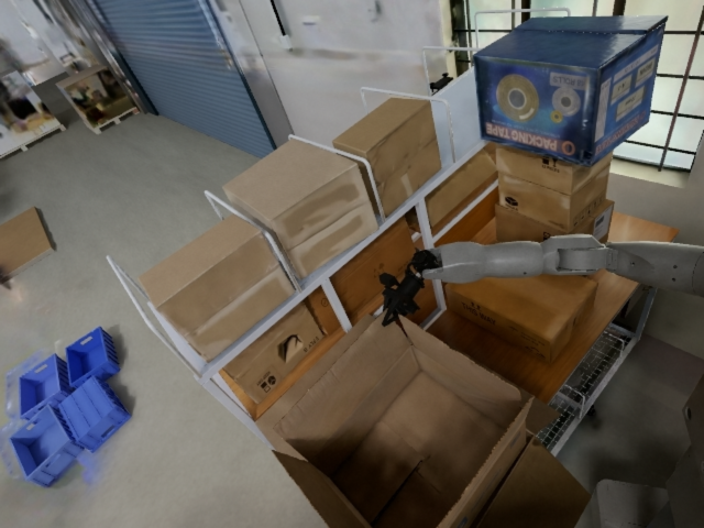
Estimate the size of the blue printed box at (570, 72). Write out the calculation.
Actual size ≈ 44.4 cm
Edges: (570, 16), (570, 162)
Size in pixels = 162 − 16 = 146 px
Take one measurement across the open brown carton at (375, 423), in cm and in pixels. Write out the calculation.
Actual size ≈ 51.1 cm
Edges: (315, 382), (487, 499)
Size in pixels = √((487 − 315)² + (499 − 382)²) = 208 px
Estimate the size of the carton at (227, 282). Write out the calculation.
Actual size ≈ 30.1 cm
Edges: (168, 323), (272, 252)
Size in pixels = √((272 − 168)² + (323 − 252)²) = 126 px
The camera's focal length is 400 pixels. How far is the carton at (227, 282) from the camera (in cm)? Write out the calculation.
Distance from the camera = focal length × actual size / size in pixels = 400 × 30.1 / 126 = 95.6 cm
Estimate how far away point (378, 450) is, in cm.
121.8
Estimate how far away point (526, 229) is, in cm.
162.5
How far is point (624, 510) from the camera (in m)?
1.638
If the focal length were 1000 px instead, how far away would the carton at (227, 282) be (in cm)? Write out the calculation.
Distance from the camera = focal length × actual size / size in pixels = 1000 × 30.1 / 126 = 238.9 cm
